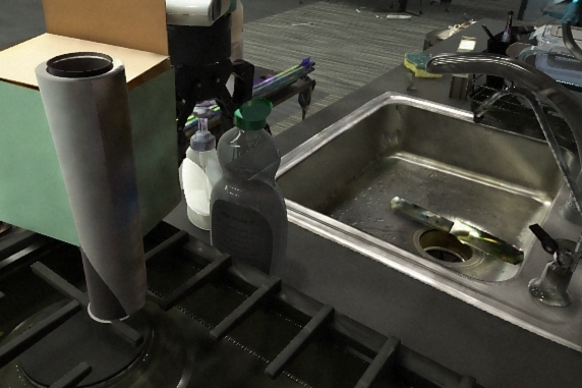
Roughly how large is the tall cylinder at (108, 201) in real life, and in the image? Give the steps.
Physical span ≈ 20.9 cm
Edges: (75, 52), (133, 313)
Span in pixels = √((133 − 75)² + (313 − 52)²) = 267 px
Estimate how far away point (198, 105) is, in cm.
119.9
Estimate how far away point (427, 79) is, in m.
1.235
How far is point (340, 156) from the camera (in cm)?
99.4
